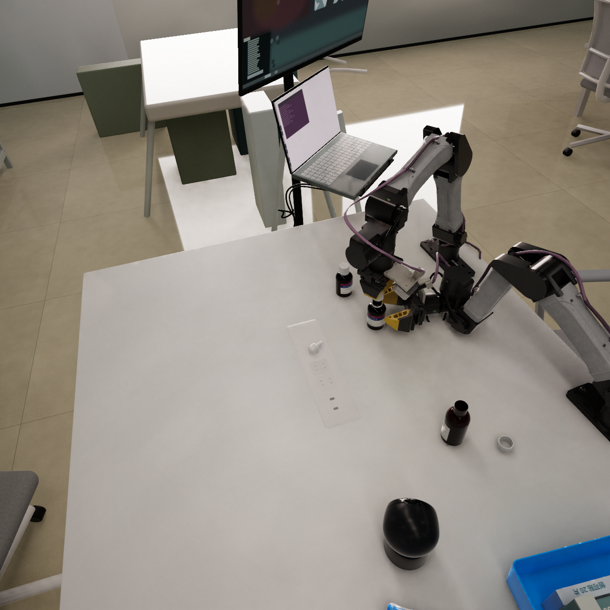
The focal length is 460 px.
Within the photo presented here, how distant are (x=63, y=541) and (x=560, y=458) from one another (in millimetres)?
1562

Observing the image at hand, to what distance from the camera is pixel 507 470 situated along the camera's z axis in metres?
0.918

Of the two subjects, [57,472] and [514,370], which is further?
[57,472]

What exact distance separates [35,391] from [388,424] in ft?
5.663

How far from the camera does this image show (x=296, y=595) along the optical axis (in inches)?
30.74

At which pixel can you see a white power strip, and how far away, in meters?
(308, 338), 1.202 meters

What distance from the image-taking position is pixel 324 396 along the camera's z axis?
3.506ft

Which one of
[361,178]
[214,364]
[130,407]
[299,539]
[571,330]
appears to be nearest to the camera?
[299,539]

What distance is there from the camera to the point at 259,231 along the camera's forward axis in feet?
9.387

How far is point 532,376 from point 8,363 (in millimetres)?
2220

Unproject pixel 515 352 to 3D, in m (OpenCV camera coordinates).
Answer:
(0.513, 0.116, 1.132)

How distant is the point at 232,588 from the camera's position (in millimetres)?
794

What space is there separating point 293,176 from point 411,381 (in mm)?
814

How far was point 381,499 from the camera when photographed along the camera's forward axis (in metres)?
0.891

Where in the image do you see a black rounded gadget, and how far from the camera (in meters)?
(412, 538), 0.719 meters

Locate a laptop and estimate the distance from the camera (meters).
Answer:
(352, 165), 1.603 meters

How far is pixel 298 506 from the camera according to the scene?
0.890 metres

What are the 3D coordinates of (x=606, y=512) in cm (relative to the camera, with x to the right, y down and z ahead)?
(55.3, 37.9, 85.1)

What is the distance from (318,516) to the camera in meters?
0.874

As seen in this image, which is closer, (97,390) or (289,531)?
(289,531)

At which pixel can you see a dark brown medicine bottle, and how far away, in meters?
(377,309), 1.169 meters
